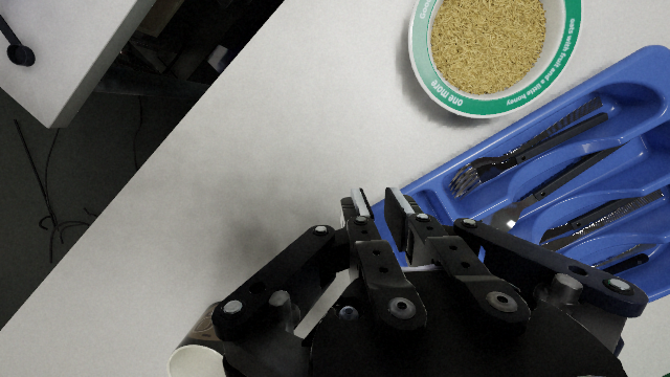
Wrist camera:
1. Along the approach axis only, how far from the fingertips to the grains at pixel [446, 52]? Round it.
0.17 metres.
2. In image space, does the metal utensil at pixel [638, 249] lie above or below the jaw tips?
Below.
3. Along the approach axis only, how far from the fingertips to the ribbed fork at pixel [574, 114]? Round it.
0.17 metres.
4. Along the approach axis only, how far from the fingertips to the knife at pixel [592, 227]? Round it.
0.14 metres.
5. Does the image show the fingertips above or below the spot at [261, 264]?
Above.
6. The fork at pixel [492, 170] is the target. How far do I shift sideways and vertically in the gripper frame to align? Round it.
Right by 0.18 metres, then down by 0.04 metres.
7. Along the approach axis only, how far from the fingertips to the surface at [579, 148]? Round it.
0.15 metres.
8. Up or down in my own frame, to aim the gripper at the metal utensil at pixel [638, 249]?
Down.
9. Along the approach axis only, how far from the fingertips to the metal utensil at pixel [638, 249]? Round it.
0.13 metres.
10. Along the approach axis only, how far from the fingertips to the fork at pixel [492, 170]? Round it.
0.17 metres.
